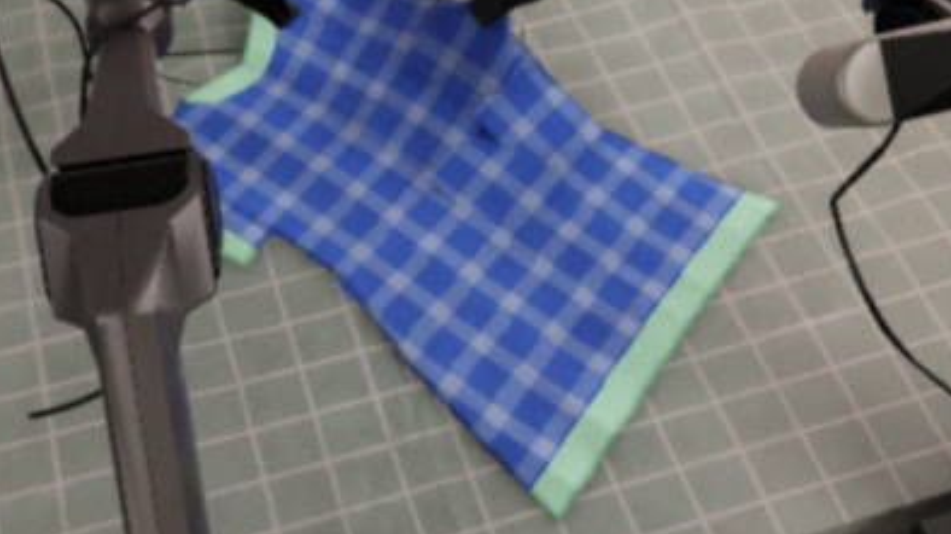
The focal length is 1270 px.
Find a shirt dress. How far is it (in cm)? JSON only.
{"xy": [529, 262], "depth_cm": 99.5}
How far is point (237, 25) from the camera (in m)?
1.16
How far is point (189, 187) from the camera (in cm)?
68.6
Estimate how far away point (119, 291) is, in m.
0.65
